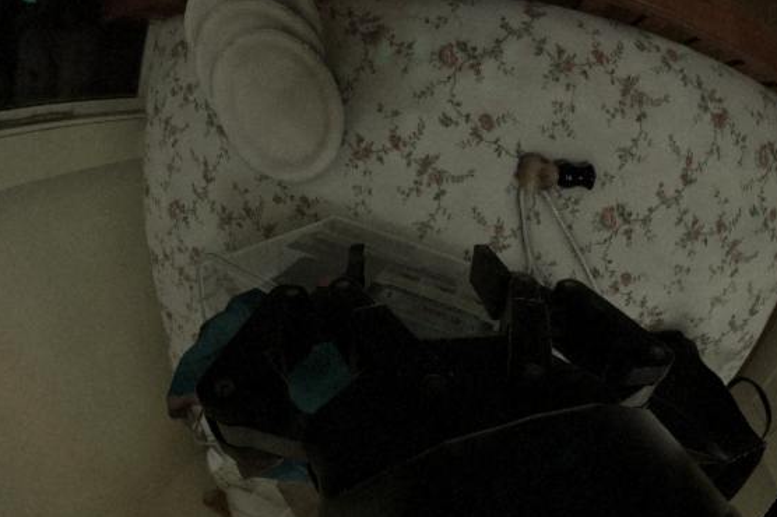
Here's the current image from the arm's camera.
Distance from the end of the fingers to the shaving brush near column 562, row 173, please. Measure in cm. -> roughly 33.7 cm
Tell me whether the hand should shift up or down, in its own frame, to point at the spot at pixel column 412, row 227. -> To aim directly at the spot at pixel column 412, row 227, the end effector must shift, in its own frame, down.
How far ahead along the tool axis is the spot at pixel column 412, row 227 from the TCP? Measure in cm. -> Approx. 34.7 cm.
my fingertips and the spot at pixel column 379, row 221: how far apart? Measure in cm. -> Roughly 38.5 cm.
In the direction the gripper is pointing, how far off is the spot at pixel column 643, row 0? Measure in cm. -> Roughly 13.4 cm.
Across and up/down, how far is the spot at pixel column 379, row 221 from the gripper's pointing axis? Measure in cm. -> You'd move 0.1 cm to the left and 10.8 cm down.
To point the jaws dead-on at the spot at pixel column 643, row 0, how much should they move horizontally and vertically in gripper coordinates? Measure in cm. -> The in-plane displacement from the gripper axis to the spot at pixel column 643, row 0 amounts to 28.0 cm to the right and 22.8 cm up.
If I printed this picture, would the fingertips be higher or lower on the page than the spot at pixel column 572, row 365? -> In the picture, the fingertips appear higher than the spot at pixel column 572, row 365.
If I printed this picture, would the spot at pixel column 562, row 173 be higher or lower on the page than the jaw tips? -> In the picture, the spot at pixel column 562, row 173 appears higher than the jaw tips.
